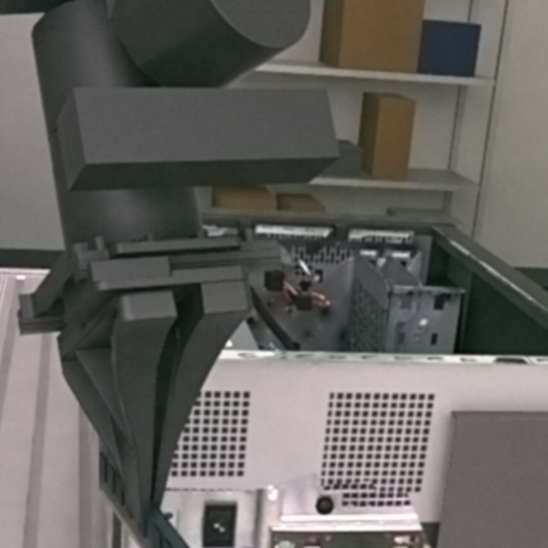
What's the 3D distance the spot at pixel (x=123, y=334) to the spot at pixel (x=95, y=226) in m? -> 0.051
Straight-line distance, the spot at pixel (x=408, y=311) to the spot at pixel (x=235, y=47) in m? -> 0.613
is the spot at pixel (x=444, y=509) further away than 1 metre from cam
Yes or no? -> no
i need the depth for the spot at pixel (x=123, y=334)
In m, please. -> 0.386
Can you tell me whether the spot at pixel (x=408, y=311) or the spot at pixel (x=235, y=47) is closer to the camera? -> spot at pixel (x=235, y=47)
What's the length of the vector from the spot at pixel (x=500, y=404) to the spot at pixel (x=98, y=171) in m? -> 0.441
